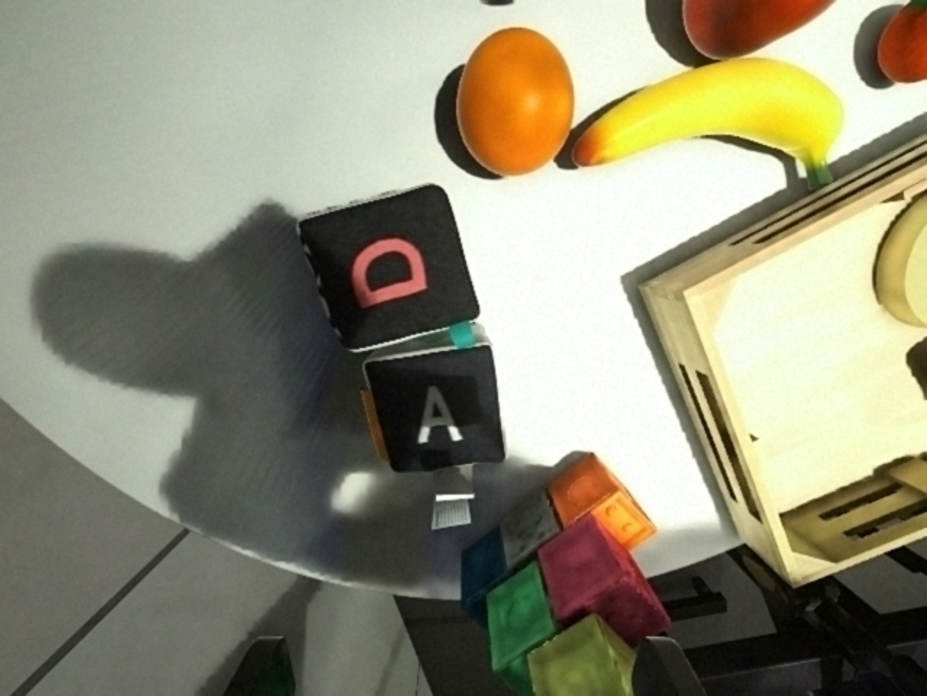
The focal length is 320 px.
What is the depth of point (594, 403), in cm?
27.7
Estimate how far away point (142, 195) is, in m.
0.23
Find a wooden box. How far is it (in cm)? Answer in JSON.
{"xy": [836, 369], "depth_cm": 26.7}
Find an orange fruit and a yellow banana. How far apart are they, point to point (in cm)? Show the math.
Orange fruit: pixel (510, 126), depth ~ 16.8 cm
Yellow banana: pixel (695, 106), depth ~ 18.8 cm
Difference in the image plane ~ 11.6 cm
Depth difference = 18.8 - 16.8 = 2.0 cm
Distance = sqrt(difference in the image plane**2 + depth difference**2) = sqrt(11.6**2 + 2.0**2) = 11.8 cm
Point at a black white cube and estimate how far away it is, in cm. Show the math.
Pixel: (364, 253)
Opposite edges: (320, 300), (466, 259)
Size in the image = sqrt((466 - 320)**2 + (300 - 259)**2) = 152 px
Actual size ~ 8.1 cm
Distance from the camera = focal length * actual size / size in the image = 320 * 8.1 / 152 = 17.1 cm
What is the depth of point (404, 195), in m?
0.16
